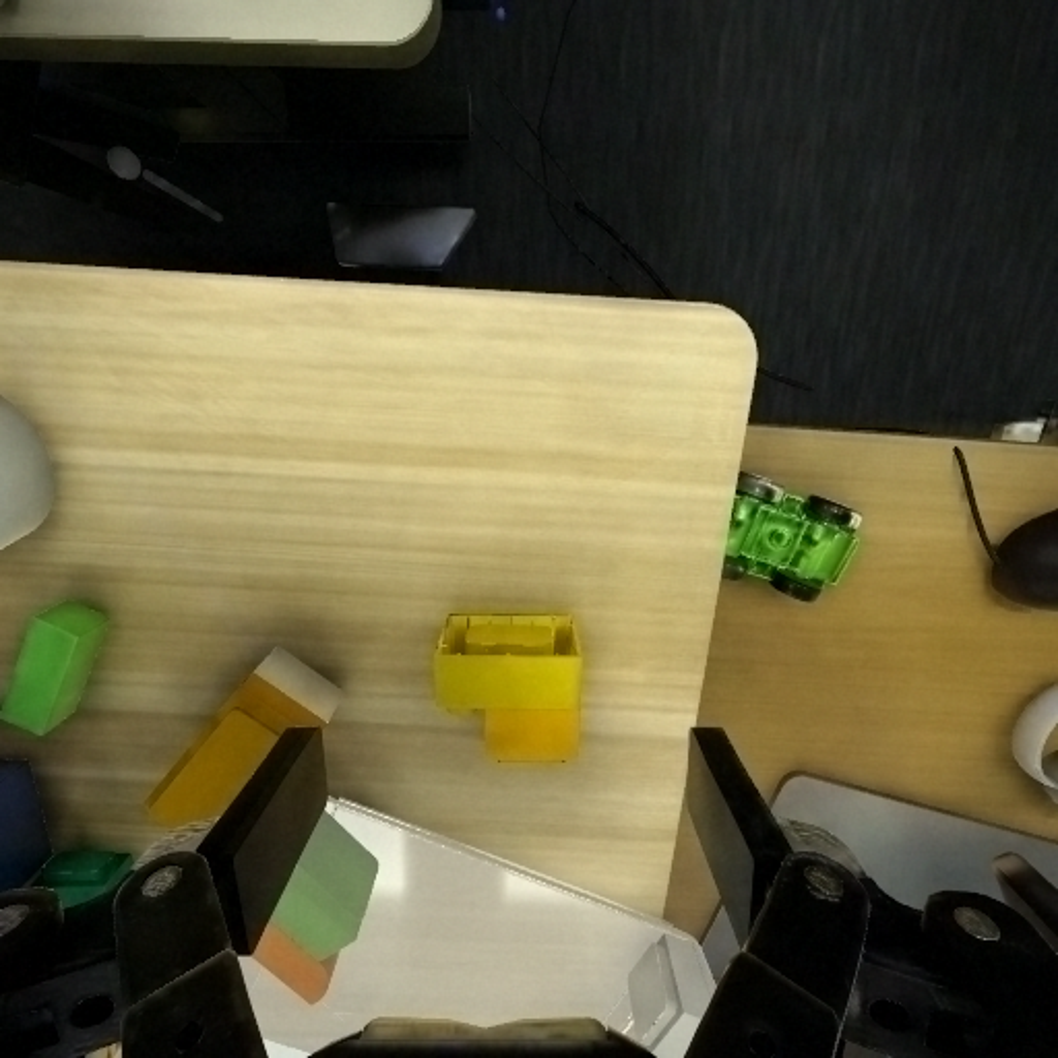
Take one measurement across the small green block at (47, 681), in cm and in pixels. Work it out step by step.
Real size ≈ 5.0 cm
Opposite edges: (29, 729), (77, 603)
Size in pixels = √((77 − 29)² + (729 − 603)²) = 135 px
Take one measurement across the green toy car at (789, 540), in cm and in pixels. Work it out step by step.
Real size ≈ 5.6 cm
Opposite edges: (776, 588), (802, 498)
Size in pixels = √((802 − 776)² + (588 − 498)²) = 94 px
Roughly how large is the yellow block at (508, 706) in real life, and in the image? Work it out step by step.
Real size ≈ 5.1 cm
Opposite edges: (508, 614), (508, 762)
Size in pixels = 762 − 614 = 148 px
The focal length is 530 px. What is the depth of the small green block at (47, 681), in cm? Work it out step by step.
Distance from the camera = focal length × real size / size in pixels = 530 × 5.0 / 135 = 19.6 cm
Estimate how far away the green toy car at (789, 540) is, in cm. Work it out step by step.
Distance from the camera = focal length × real size / size in pixels = 530 × 5.6 / 94 = 31.6 cm
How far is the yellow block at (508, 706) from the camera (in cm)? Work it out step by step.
Distance from the camera = focal length × real size / size in pixels = 530 × 5.1 / 148 = 18.3 cm
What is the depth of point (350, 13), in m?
0.206
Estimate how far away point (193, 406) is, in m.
0.179
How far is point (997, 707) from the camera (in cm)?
37.0
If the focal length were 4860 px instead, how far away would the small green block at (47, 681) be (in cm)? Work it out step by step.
Distance from the camera = focal length × real size / size in pixels = 4860 × 5.0 / 135 = 180.0 cm
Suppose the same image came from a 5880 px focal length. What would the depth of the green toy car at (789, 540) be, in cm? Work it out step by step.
Distance from the camera = focal length × real size / size in pixels = 5880 × 5.6 / 94 = 350.3 cm
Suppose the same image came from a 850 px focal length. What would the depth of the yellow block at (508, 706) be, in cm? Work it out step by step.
Distance from the camera = focal length × real size / size in pixels = 850 × 5.1 / 148 = 29.3 cm
